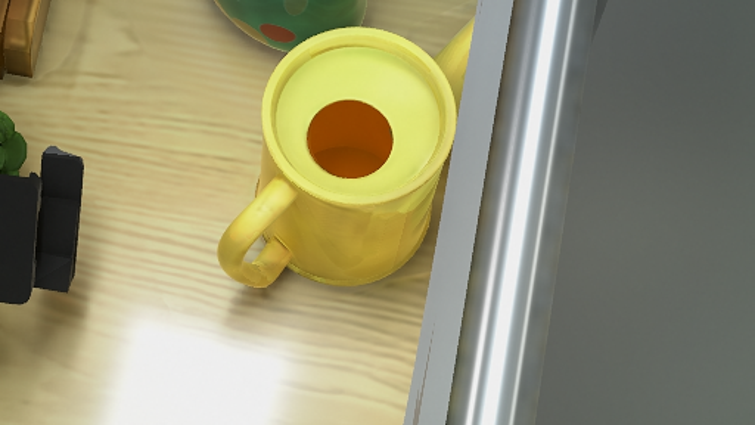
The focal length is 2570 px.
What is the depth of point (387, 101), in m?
1.272
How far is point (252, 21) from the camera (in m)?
1.364
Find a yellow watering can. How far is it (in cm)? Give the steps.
Pixel: (375, 102)
Opposite edges: (261, 122), (440, 174)
Span in the image = √((440 - 261)² + (174 - 122)²) = 186 px
Physical span ≈ 9.1 cm
Depth = focal length × physical span / span in the image = 2570 × 9.1 / 186 = 125.7 cm
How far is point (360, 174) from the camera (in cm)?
137.2
